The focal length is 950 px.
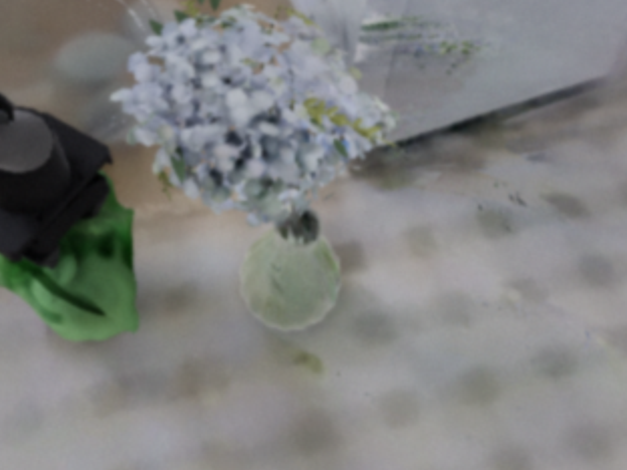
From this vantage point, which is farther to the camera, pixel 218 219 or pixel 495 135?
pixel 495 135

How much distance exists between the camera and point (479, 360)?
82.8 cm

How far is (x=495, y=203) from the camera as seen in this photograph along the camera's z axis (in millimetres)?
903

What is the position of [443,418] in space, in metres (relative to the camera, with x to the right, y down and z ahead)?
(0.110, 0.155, 0.801)

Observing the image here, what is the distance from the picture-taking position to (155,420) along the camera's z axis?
2.564 ft

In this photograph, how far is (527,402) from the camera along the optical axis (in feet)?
2.669

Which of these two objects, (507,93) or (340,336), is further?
(507,93)

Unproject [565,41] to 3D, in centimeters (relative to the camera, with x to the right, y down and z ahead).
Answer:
(23.3, -17.9, 86.3)

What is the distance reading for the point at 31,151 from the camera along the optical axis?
23.26 inches

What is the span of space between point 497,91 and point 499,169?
0.078 meters

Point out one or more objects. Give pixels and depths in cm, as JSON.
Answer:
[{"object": "pale green vase", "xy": [286, 286], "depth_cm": 75.1}, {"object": "pale blue artificial flowers", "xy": [177, 89], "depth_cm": 54.8}]

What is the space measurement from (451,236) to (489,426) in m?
0.183

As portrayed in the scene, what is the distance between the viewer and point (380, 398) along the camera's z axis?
31.69 inches

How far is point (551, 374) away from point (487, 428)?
0.261ft

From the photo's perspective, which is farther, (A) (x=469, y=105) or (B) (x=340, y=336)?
(A) (x=469, y=105)

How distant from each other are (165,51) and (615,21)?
45.8 centimetres

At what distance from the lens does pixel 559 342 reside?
2.762 ft

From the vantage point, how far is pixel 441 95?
85.6 cm
